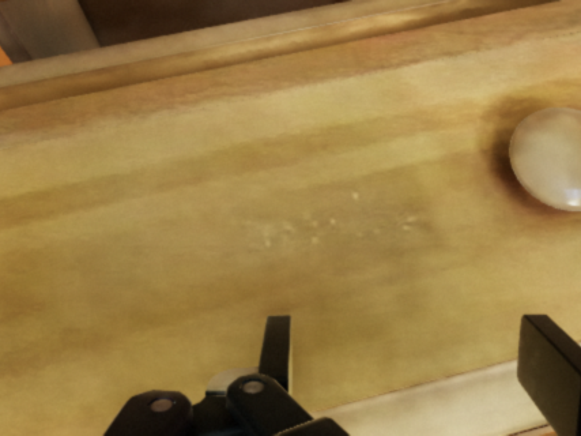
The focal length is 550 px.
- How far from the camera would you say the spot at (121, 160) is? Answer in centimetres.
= 23.9
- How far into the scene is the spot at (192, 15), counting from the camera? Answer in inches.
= 20.1
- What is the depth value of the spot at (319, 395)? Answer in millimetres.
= 202
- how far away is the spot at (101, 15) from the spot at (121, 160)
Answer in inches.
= 12.0
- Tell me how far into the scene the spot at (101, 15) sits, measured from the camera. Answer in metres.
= 0.486
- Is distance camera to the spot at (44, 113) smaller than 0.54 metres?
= yes
